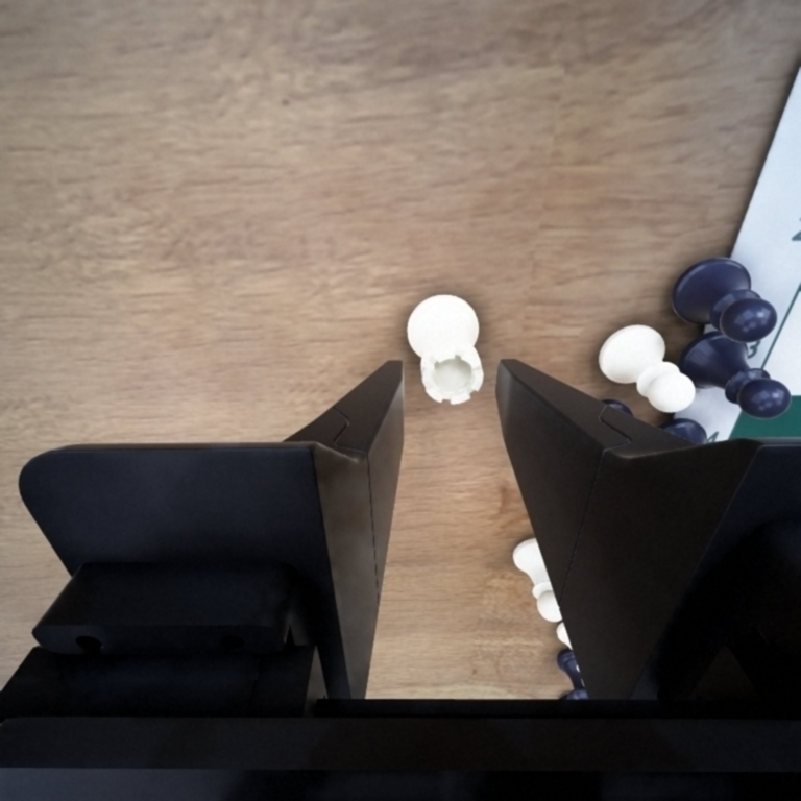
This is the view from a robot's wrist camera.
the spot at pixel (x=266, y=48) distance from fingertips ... 0.09 meters
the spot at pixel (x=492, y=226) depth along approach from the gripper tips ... 0.04 meters
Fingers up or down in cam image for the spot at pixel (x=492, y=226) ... up
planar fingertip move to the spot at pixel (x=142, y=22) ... left 0.08 meters / up 0.08 meters
